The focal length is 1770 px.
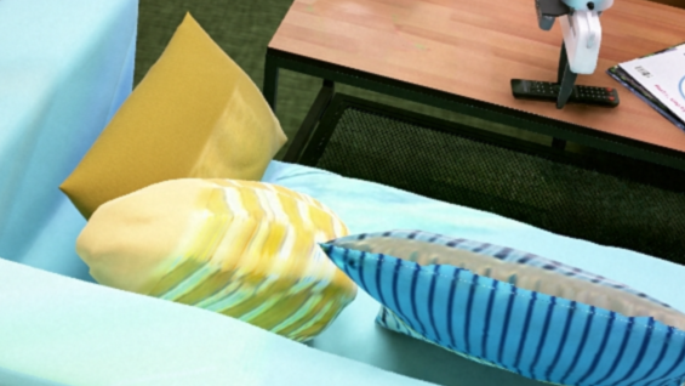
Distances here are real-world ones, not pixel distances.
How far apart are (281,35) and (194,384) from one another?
110.3cm

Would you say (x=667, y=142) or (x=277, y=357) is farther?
(x=667, y=142)

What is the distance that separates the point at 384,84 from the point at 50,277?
0.967 meters

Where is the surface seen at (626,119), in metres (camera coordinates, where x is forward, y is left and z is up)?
(2.812, -0.451, 0.117)

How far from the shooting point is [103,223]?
2.075 metres

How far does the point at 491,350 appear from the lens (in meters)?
2.009

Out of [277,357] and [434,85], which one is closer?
[277,357]

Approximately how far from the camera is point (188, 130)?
94.56 inches

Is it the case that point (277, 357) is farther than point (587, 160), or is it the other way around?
point (587, 160)

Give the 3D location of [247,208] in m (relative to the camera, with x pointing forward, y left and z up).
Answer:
(2.132, 0.114, -0.018)

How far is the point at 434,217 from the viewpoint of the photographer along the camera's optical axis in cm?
258.9

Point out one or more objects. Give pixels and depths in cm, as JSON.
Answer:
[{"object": "black remote control", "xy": [552, 95], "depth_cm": 280.8}, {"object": "blue striped pillow", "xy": [631, 347], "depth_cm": 190.8}]

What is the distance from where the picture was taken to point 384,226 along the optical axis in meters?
2.552

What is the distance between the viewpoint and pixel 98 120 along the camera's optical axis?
8.471 ft

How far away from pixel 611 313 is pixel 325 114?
147.6cm

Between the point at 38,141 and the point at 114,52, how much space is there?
271 millimetres

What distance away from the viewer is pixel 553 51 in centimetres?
295.5

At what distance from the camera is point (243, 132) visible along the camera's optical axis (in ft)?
8.177
